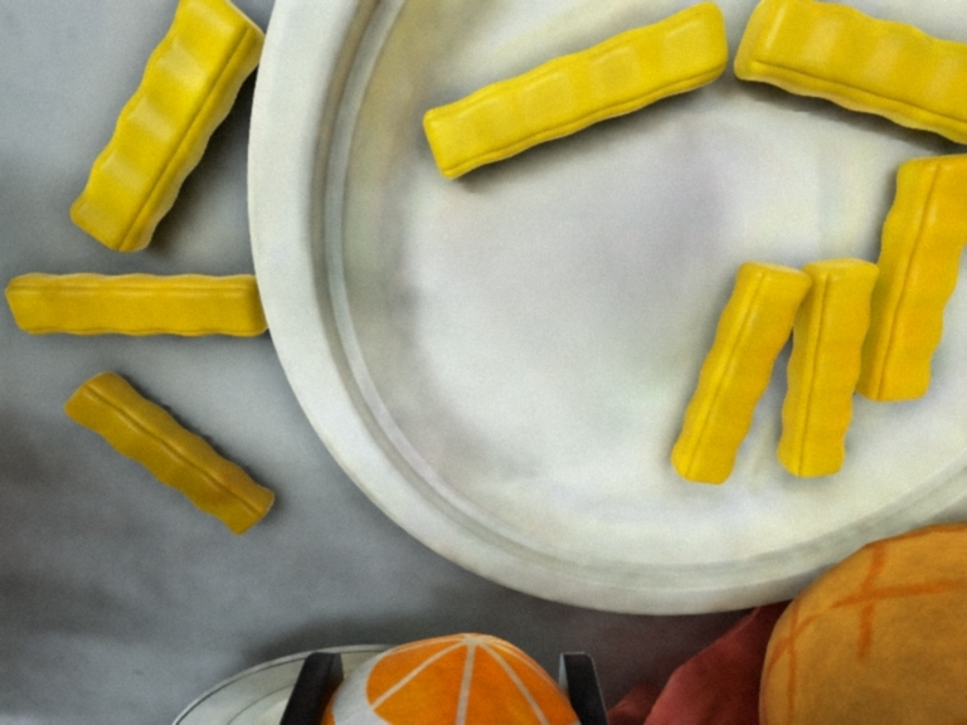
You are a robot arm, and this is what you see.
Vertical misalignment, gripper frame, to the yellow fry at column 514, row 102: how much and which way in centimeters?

up: 12.1 centimetres

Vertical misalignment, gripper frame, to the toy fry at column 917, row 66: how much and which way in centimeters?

up: 12.6 centimetres

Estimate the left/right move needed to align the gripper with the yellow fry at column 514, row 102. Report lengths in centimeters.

right: 1.3 centimetres

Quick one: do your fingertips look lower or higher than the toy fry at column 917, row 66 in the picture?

lower

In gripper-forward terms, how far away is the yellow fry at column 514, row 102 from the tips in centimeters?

1.1 centimetres

